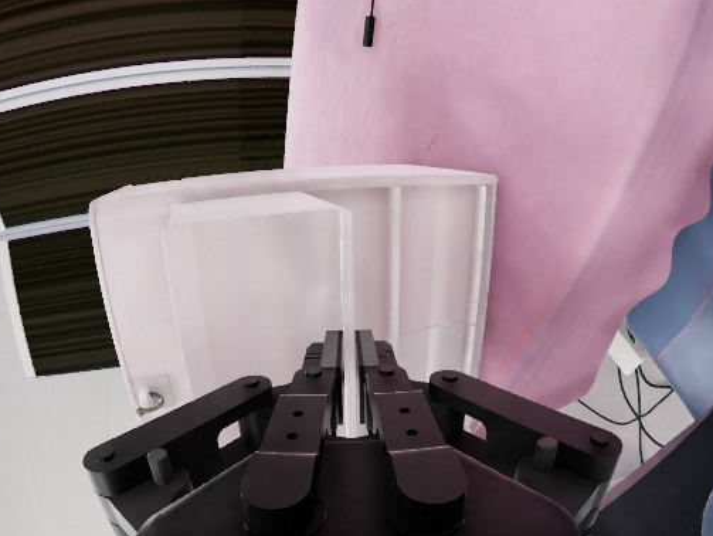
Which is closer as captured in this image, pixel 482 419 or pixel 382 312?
pixel 482 419

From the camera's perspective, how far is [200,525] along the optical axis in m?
0.058

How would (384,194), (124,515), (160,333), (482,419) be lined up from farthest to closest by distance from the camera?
(384,194) → (160,333) → (482,419) → (124,515)

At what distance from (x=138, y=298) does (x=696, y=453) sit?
0.459 m

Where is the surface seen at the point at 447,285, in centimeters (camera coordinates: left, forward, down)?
(-6.3, 27.8, 1.2)

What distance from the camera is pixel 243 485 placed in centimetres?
5.9

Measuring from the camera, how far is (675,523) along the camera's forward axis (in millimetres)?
201

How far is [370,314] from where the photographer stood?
260 millimetres

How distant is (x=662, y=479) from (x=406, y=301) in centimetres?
26.6

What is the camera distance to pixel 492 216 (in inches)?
10.54

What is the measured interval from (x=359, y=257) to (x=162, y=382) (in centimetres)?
13.9

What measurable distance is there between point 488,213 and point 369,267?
94 millimetres

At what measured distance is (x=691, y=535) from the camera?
0.191 meters

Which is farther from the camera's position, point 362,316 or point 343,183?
point 362,316

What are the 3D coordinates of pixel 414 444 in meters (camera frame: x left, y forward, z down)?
(-0.012, 0.074, 0.035)

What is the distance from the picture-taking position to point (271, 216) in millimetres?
144

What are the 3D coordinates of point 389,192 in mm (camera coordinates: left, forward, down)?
(-20, 242, -46)

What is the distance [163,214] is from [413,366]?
196 millimetres

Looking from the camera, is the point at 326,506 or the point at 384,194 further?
the point at 384,194

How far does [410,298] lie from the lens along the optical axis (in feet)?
0.881

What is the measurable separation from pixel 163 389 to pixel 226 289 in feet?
0.356

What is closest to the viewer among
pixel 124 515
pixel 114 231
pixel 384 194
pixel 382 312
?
pixel 124 515

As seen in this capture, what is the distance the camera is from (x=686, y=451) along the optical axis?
0.253m
